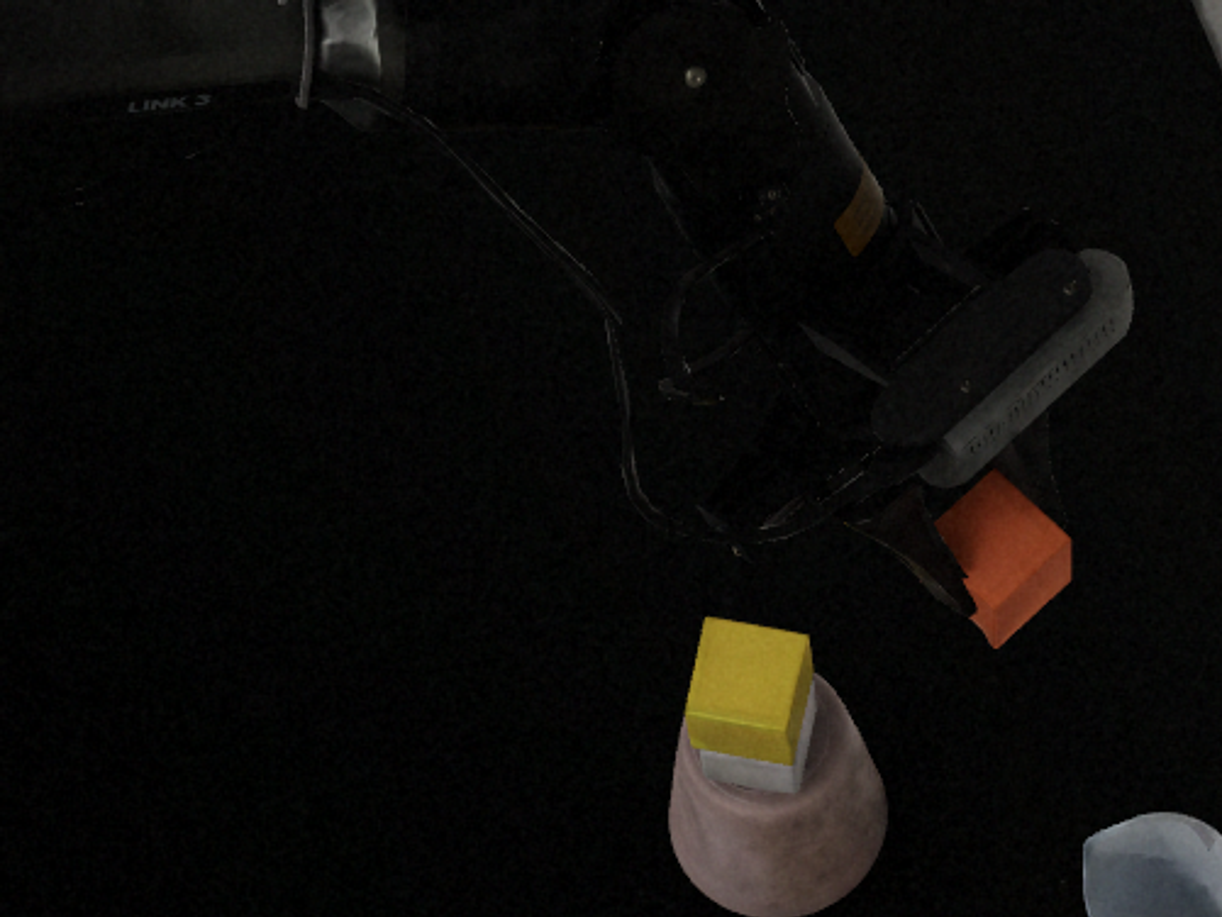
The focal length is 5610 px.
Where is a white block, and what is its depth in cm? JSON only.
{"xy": [718, 764], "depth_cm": 184.9}
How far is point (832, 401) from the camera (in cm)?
170.8
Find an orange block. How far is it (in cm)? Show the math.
Pixel: (998, 537)
Edge pixels: (966, 585), (1043, 513)
Size in the image = √((1043 − 966)² + (585 − 513)²) = 105 px
Actual size ≈ 3.4 cm
Depth = focal length × actual size / size in the image = 5610 × 3.4 / 105 = 181.7 cm
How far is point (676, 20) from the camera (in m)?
1.617
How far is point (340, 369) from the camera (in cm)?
202.2
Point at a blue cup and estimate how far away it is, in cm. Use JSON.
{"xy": [1135, 908], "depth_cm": 186.9}
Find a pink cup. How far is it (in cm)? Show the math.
Pixel: (808, 859)
Edge pixels: (672, 841), (877, 771)
Size in the image = √((877 − 672)² + (841 − 771)²) = 217 px
Actual size ≈ 7.6 cm
Depth = focal length × actual size / size in the image = 5610 × 7.6 / 217 = 196.5 cm
